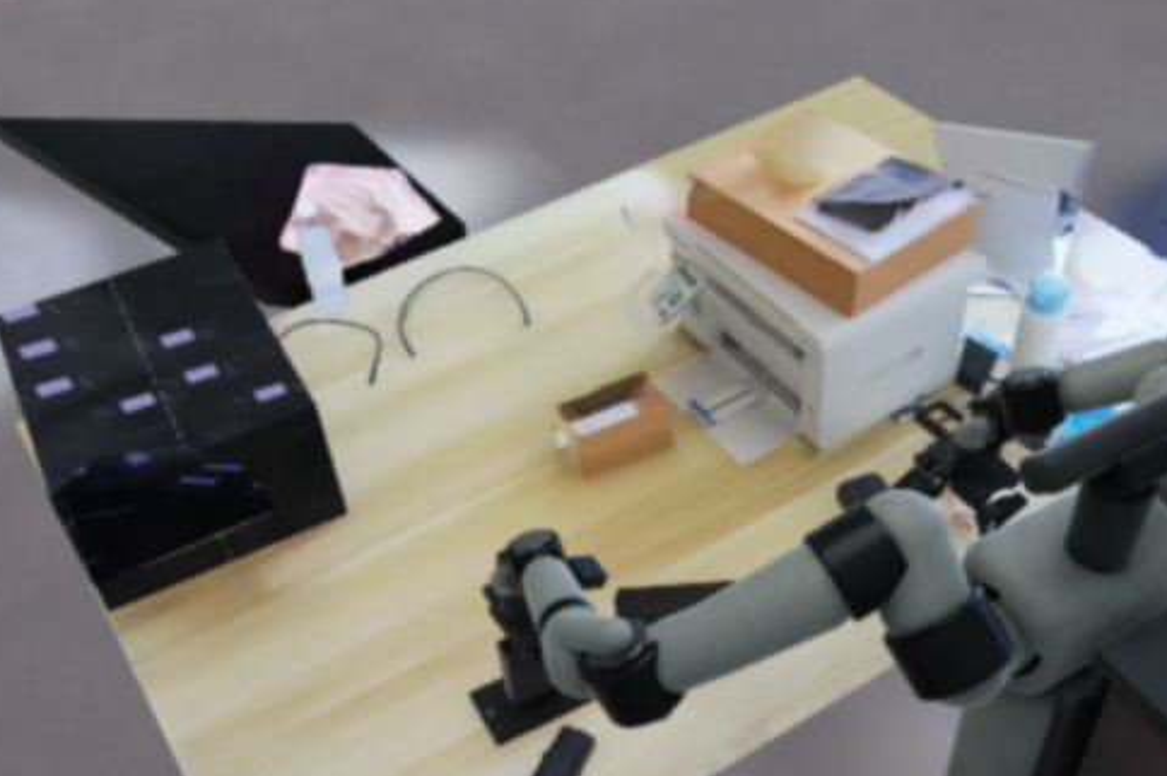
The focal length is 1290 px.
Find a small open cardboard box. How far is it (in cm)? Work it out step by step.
Location: (591, 442)
Opposite edges: (557, 444), (668, 402)
Size in the image = √((668 − 557)² + (444 − 402)²) = 119 px
Real size ≈ 18.5 cm
Distance = focal length × real size / size in the image = 1290 × 18.5 / 119 = 200.5 cm
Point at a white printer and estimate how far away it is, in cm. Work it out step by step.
Location: (743, 328)
Opposite edges: (658, 328), (954, 371)
Size in the image = √((954 − 658)² + (371 − 328)²) = 299 px
Real size ≈ 46.9 cm
Distance = focal length × real size / size in the image = 1290 × 46.9 / 299 = 202.3 cm
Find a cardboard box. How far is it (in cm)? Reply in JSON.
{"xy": [787, 157], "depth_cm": 197.5}
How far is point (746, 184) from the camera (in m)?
1.935
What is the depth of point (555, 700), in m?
1.696
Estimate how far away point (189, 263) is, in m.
2.088
